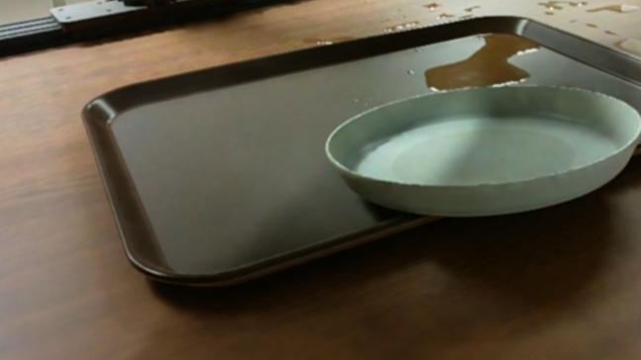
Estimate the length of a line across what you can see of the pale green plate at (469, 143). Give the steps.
True size ≈ 18.1 cm
Edges: (330, 163), (639, 139)
Apparent size = sqrt((639 - 330)^2 + (163 - 139)^2) = 310 px
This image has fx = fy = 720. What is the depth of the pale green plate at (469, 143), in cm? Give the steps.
Distance from the camera = focal length * true size / apparent size = 720 * 18.1 / 310 = 42.0 cm
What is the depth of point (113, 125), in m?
0.54
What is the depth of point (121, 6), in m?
0.76
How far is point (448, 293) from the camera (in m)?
0.34
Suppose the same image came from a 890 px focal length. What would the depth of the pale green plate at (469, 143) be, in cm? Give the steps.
Distance from the camera = focal length * true size / apparent size = 890 * 18.1 / 310 = 52.0 cm
